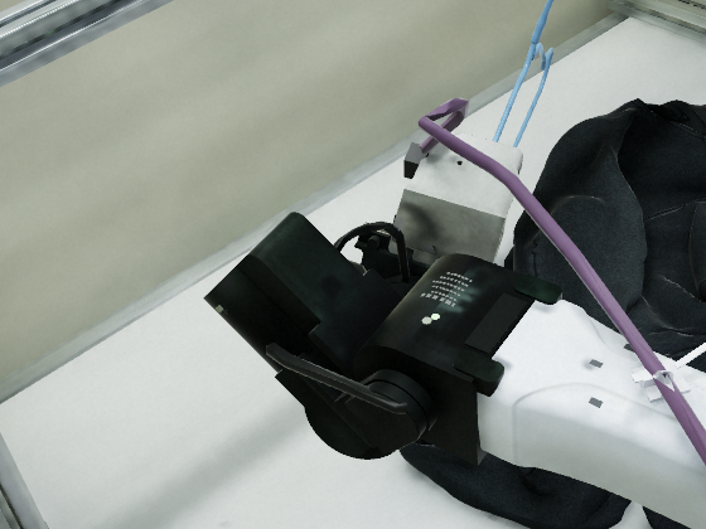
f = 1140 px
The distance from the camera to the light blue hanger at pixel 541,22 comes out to 78.0 centimeters.
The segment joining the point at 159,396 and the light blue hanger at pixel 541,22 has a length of 56.2 centimeters.
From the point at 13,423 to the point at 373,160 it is 52.9 centimeters.
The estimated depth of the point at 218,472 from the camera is 104.9 centimeters.
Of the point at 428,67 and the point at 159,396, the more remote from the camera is the point at 428,67.
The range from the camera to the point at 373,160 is 138.7 centimeters.
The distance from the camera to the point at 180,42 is 115.7 centimeters.
